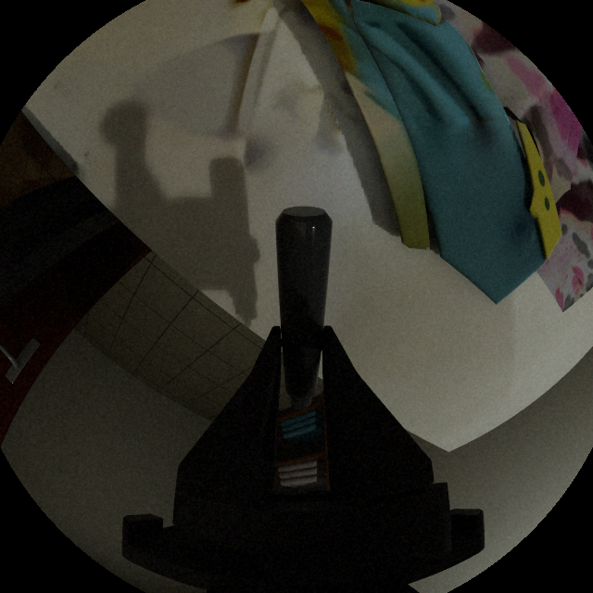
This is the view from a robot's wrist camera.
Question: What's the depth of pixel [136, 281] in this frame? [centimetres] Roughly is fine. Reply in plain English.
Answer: Pixel [136, 281] has a depth from the camera of 133 cm.

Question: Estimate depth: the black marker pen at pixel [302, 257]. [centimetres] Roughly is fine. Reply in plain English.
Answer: From the lens, the black marker pen at pixel [302, 257] is about 7 cm away.

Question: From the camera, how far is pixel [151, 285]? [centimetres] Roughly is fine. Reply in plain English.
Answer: Pixel [151, 285] lies at roughly 135 cm from the camera.

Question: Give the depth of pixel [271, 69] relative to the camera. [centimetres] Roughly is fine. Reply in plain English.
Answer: The range from the camera to pixel [271, 69] is 9 cm.

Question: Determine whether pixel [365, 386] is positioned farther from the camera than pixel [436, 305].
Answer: No.

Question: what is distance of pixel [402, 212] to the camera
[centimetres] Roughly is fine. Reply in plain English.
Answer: Pixel [402, 212] sits 12 cm from the camera.

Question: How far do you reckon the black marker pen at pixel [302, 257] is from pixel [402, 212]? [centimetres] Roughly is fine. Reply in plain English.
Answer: The estimated distance from pixel [402, 212] to the black marker pen at pixel [302, 257] is 8 cm.

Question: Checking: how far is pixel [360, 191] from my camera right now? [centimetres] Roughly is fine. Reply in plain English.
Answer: Along the camera's viewing axis, pixel [360, 191] is 13 cm out.

